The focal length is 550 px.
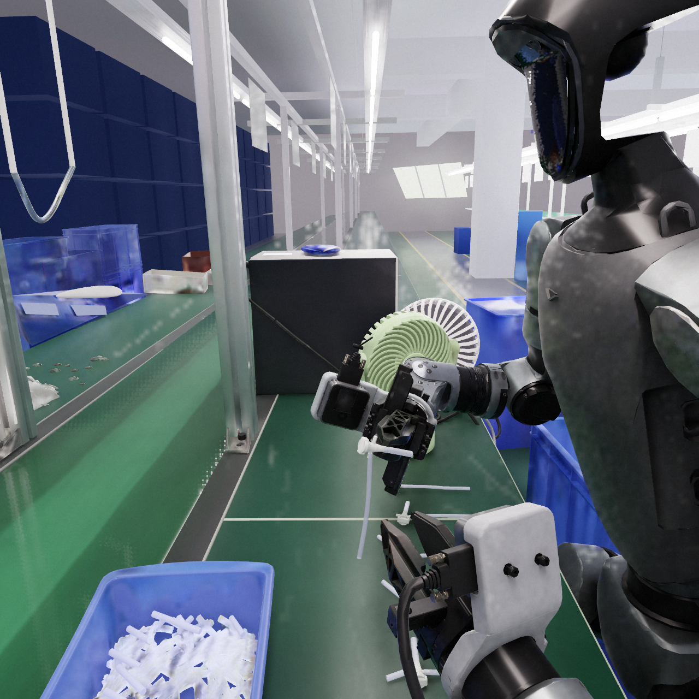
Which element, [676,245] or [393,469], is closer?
[676,245]

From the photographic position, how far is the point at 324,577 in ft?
1.75

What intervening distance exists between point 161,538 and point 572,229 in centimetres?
52.2

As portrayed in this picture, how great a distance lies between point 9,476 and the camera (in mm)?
748

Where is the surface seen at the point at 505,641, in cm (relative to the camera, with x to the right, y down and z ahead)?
(8.0, 14.9, 28.0)

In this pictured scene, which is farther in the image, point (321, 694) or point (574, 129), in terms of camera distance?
point (321, 694)

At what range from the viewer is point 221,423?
0.91m

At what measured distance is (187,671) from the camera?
0.41 metres

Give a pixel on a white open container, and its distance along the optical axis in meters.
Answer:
(190,285), 2.274 meters

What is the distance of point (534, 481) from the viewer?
129.8cm

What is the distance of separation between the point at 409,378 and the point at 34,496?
1.695ft

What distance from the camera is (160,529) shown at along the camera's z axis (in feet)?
2.04

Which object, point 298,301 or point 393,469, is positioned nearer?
point 393,469

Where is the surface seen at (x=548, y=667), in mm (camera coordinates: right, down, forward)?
(101, 161, 279)

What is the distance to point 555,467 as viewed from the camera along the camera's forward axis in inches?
46.12

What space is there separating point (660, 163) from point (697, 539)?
0.901 feet

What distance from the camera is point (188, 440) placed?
84.8cm

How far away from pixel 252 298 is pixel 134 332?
0.78 metres
